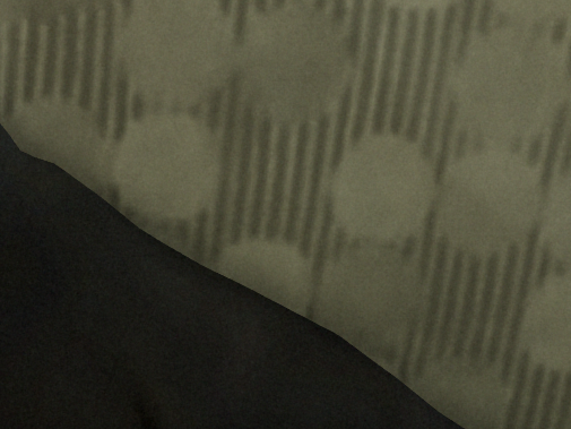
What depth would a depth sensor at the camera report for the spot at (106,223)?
Measured from the camera, the spot at (106,223) is 14.6 cm away.

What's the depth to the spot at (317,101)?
Seen from the camera, the spot at (317,101) lies at a depth of 17.8 cm.

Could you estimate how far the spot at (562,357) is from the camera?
The depth of the spot at (562,357) is 19.3 cm.

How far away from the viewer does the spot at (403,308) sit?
The spot at (403,308) lies at roughly 18.9 cm from the camera.

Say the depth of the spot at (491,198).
Relative to the camera, the spot at (491,198) sits at a depth of 18.4 cm.

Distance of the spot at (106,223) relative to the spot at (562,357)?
The spot at (562,357) and the spot at (106,223) sit about 7.4 cm from each other.

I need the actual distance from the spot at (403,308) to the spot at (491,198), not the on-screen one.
The direct distance between the spot at (403,308) and the spot at (491,198) works out to 1.8 cm.

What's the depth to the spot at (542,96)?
The spot at (542,96) appears at a camera distance of 17.9 cm.

